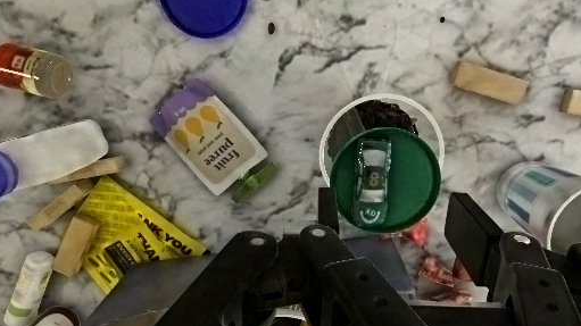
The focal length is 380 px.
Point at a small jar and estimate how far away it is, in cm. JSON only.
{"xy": [22, 72], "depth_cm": 35.7}
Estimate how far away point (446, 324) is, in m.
0.086
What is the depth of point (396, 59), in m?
0.402
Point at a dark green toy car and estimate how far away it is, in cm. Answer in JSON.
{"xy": [374, 209], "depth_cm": 29.6}
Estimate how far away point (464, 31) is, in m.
0.395
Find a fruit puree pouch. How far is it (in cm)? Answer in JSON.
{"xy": [213, 126], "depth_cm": 39.2}
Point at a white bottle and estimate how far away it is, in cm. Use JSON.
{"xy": [83, 139], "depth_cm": 36.4}
